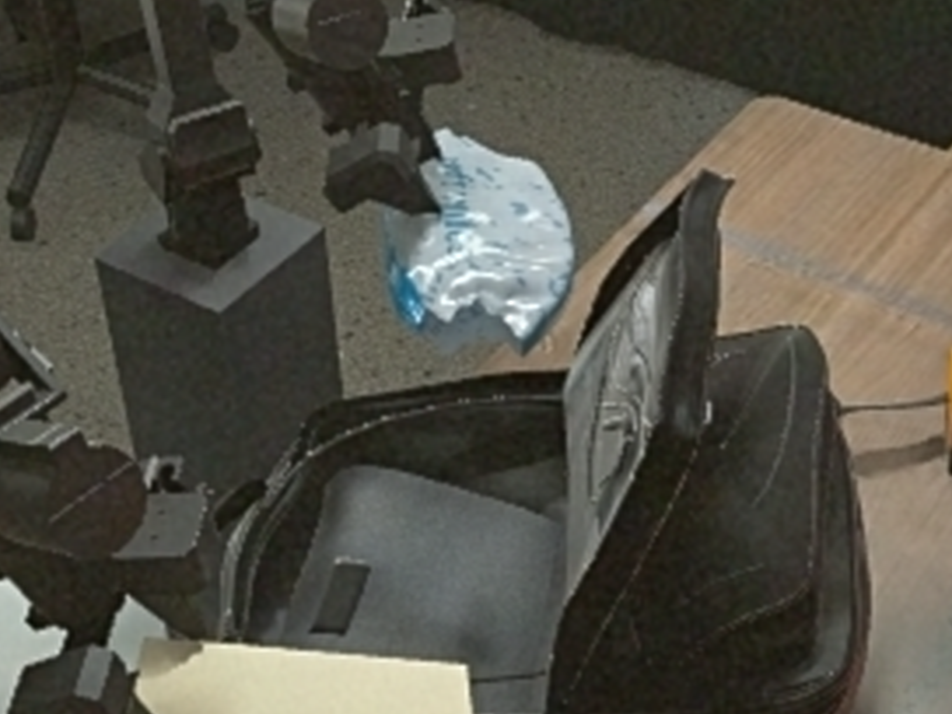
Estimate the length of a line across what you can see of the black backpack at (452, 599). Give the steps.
Physical size ≈ 41.0 cm
Opposite edges: (220, 598), (870, 602)
Apparent size = sqrt((870 - 220)^2 + (602 - 598)^2) = 650 px
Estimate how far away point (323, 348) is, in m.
1.894
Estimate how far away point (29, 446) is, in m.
1.023
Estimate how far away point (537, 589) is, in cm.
143.7
